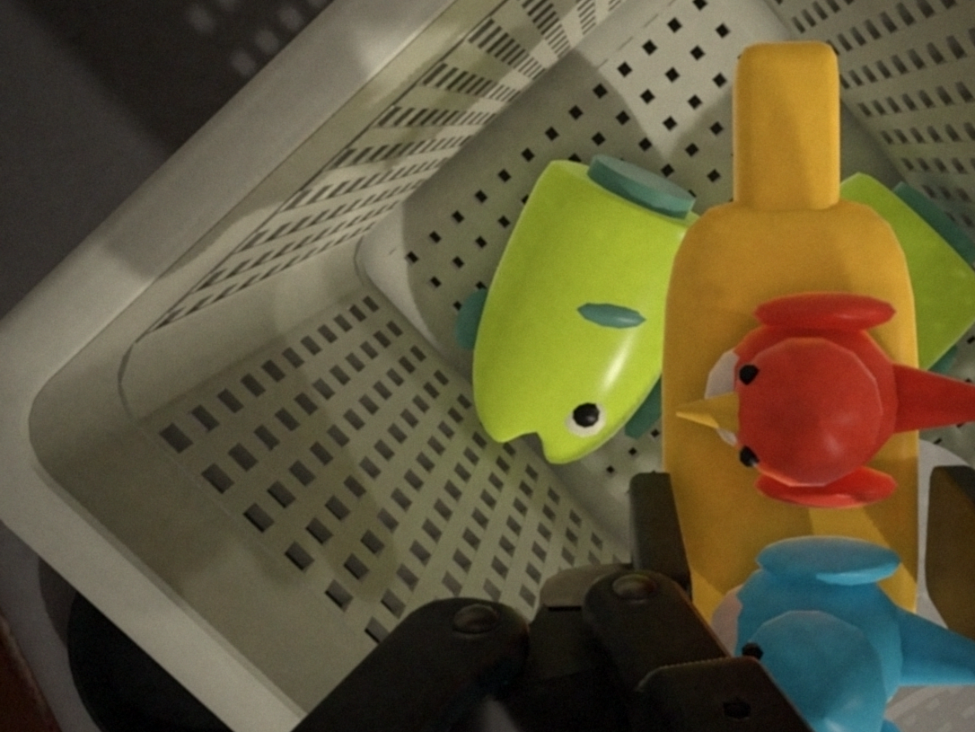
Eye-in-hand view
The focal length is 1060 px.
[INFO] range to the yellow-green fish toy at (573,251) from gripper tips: 4.0 in
